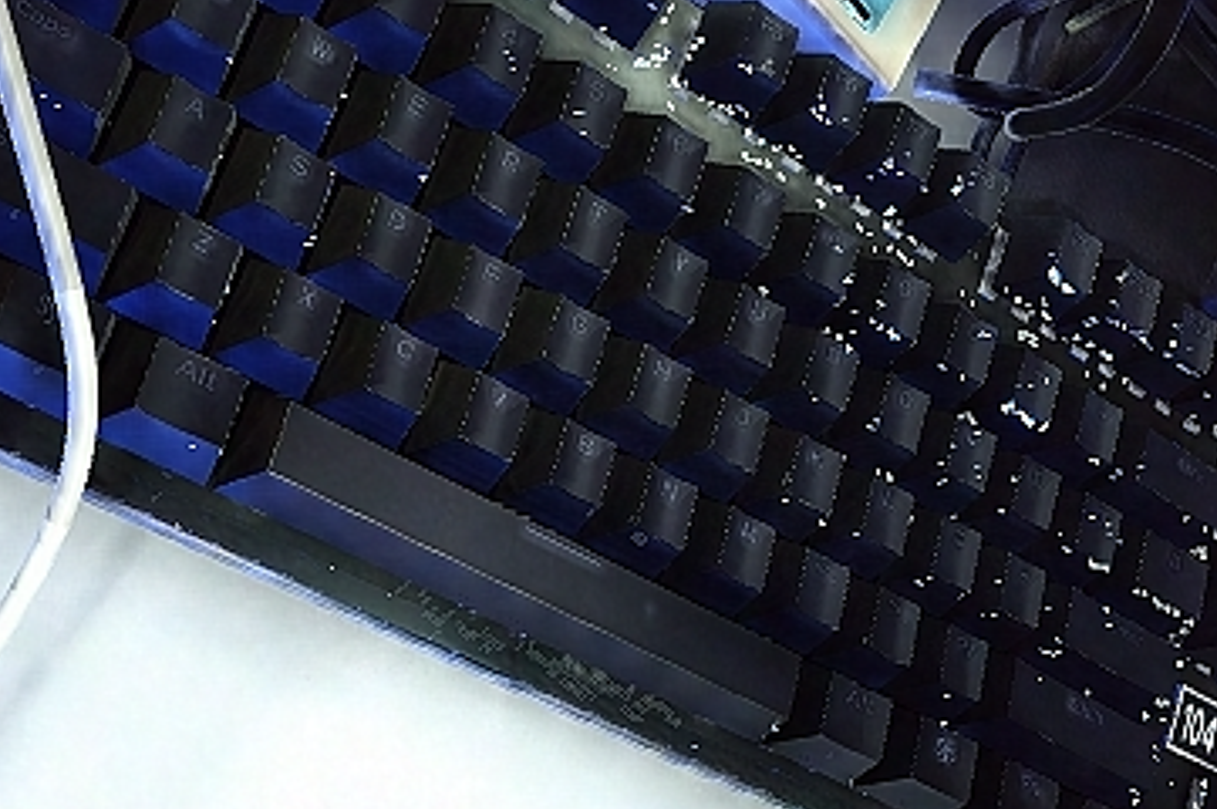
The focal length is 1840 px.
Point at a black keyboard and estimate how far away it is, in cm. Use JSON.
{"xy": [713, 305], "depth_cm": 33.7}
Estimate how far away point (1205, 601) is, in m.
0.40
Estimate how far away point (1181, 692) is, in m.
0.41
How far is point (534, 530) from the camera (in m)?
0.31
